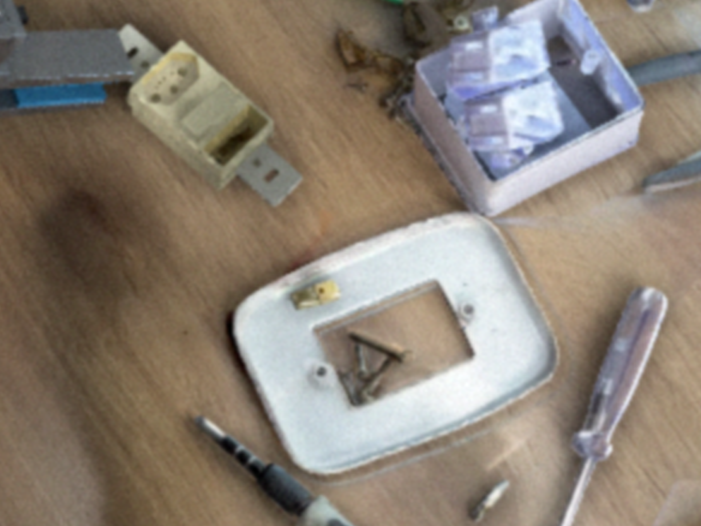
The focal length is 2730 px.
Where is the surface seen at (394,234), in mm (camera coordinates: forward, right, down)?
(1199, 19, -13)

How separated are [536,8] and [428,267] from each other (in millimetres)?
124

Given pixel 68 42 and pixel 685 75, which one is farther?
pixel 685 75

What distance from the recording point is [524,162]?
3.932 feet

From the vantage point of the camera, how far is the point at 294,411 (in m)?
1.173

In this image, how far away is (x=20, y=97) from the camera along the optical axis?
3.801 feet

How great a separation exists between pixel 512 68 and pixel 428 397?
0.480ft

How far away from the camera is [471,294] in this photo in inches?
47.20

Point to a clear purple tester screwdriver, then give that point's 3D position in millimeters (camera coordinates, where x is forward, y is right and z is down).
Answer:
(622, 375), at (1178, 117, 49)

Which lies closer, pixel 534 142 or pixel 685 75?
pixel 534 142

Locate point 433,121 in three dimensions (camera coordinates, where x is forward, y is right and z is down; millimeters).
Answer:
(1199, 36, -62)

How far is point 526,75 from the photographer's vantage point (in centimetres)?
117.0

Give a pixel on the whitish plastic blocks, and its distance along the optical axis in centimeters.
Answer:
[517,56], 116.9 centimeters

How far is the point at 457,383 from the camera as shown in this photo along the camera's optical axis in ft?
3.886

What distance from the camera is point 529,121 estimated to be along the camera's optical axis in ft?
3.822

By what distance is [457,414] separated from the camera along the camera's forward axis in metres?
1.180

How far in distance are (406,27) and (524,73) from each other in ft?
0.297

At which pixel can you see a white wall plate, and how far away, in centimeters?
(529, 347), 119.3 centimeters

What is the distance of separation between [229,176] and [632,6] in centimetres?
20.0
